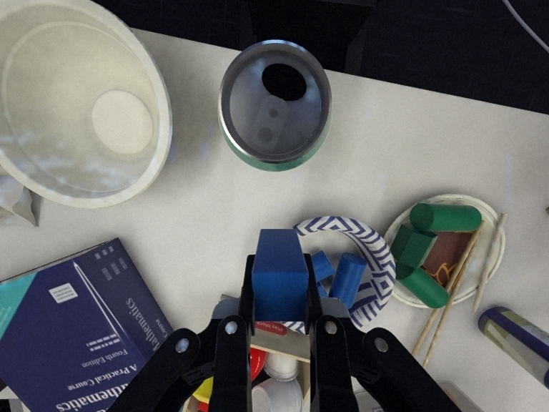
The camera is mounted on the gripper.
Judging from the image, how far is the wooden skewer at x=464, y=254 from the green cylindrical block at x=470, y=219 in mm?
~48 millimetres

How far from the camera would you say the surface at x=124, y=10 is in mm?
I'd say 802 millimetres.

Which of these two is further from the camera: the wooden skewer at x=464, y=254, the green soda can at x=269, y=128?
The more distant is the wooden skewer.

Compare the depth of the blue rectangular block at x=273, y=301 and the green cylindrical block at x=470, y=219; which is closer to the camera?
The blue rectangular block is closest.

